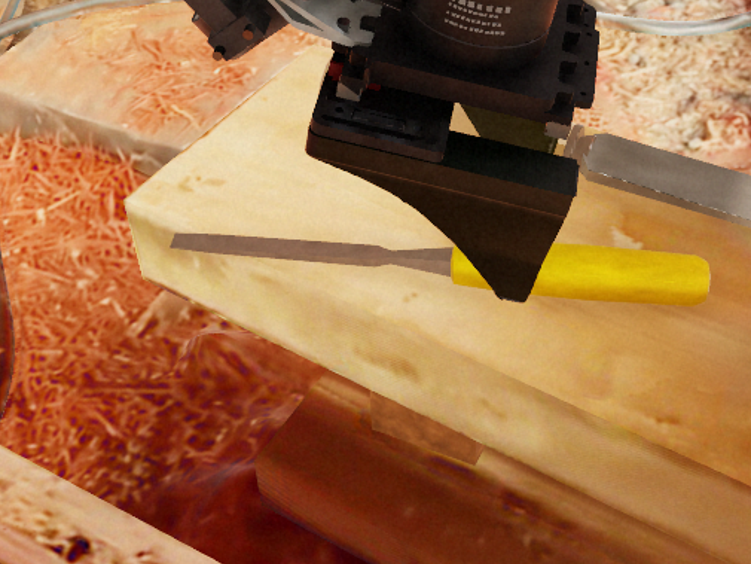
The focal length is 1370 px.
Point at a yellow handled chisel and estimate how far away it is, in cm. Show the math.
Location: (649, 276)
Endpoints: (619, 302), (624, 248)
Span in the image = sqrt((624 - 619)^2 + (302 - 248)^2) = 54 px
Real span: about 2.4 cm
Distance = focal length * real span / span in the image = 1370 * 2.4 / 54 = 60.9 cm
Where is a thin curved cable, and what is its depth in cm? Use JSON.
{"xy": [2, 296], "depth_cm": 97.5}
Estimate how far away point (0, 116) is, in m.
1.074
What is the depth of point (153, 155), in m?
0.998
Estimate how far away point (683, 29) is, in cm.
116.9
